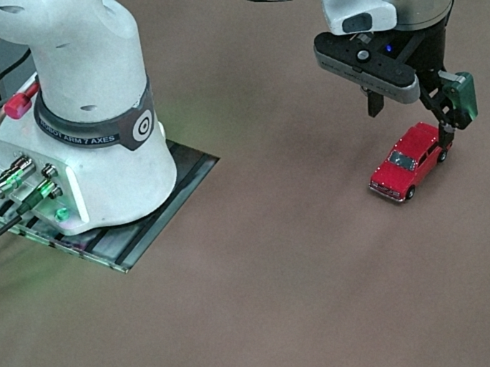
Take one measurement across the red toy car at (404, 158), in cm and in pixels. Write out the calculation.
Physical span ≈ 4.9 cm
Edge pixels: (392, 148), (424, 176)
Span in the image = √((424 − 392)² + (176 − 148)²) = 43 px
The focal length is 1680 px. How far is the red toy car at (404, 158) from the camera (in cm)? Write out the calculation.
Depth = focal length × physical span ÷ span in the image = 1680 × 4.9 ÷ 43 = 191.4 cm
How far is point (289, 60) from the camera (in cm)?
201.8
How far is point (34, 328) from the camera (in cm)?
176.7
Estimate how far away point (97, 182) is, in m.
1.792
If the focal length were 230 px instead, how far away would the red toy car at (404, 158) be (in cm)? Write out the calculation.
Depth = focal length × physical span ÷ span in the image = 230 × 4.9 ÷ 43 = 26.2 cm
